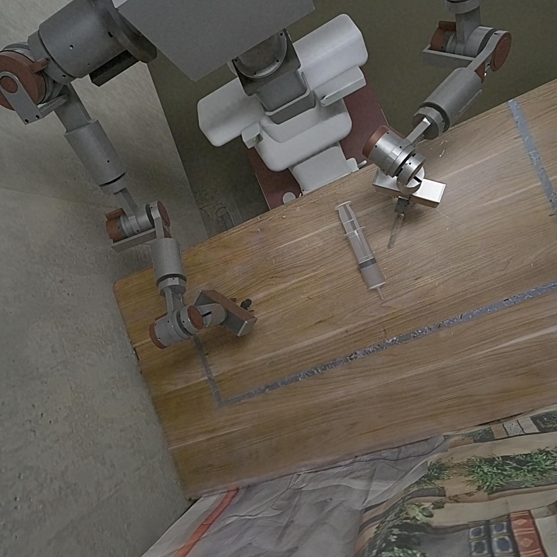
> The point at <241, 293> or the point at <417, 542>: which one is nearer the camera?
The point at <417, 542>.
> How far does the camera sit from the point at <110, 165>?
Roughly 93.8 centimetres.
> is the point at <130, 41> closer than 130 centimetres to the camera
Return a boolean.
True
